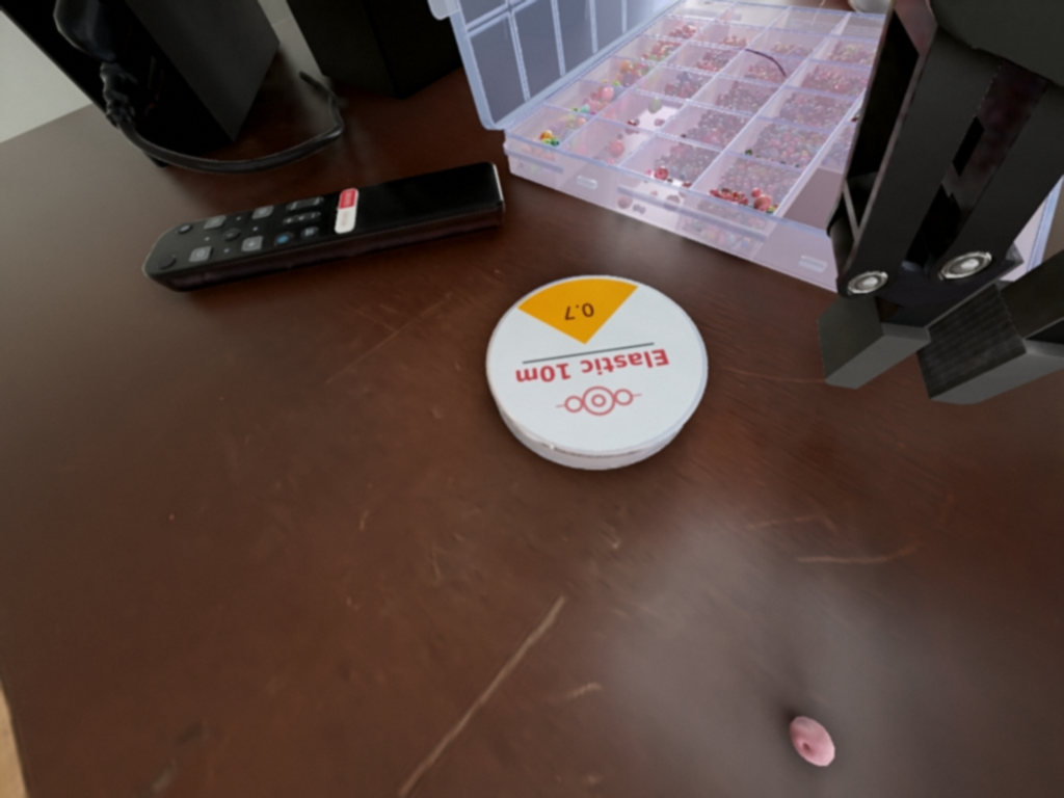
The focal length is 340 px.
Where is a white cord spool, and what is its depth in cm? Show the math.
Position in the image: (607, 396)
Endpoints: (486, 372), (707, 372)
Apparent size = 707 - 486 = 221 px
Physical size ≈ 6.5 cm
Distance from the camera = focal length * physical size / apparent size = 340 * 6.5 / 221 = 10.0 cm
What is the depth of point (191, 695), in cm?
8.5
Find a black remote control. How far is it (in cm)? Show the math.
Position in the image: (334, 213)
Endpoints: (143, 266), (501, 193)
Apparent size = sqrt((501 - 143)^2 + (266 - 193)^2) = 365 px
Physical size ≈ 15.9 cm
Distance from the camera = focal length * physical size / apparent size = 340 * 15.9 / 365 = 14.8 cm
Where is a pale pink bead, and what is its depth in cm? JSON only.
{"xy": [814, 743], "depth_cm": 6.6}
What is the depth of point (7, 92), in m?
0.27
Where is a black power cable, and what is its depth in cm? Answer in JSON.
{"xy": [129, 100], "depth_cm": 16.8}
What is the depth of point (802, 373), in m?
0.11
